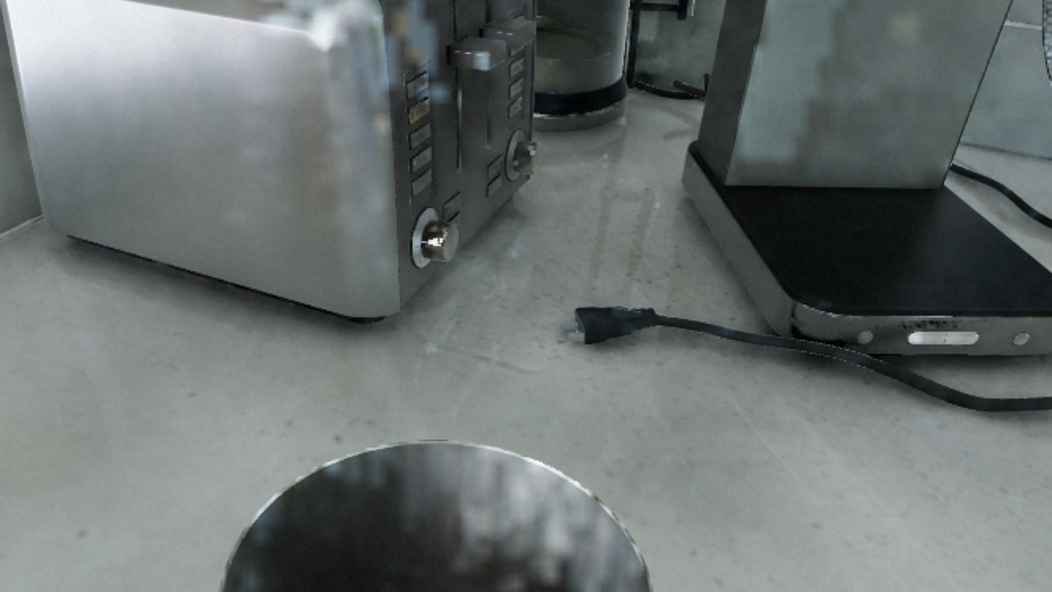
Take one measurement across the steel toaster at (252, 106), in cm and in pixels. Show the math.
Real span ~ 33.6 cm
Edges: (22, 112), (534, 100)
Span in the image = sqrt((534 - 22)**2 + (112 - 100)**2) = 512 px
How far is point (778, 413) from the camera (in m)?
0.48
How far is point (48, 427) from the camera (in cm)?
44.8
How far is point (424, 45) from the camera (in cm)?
47.8
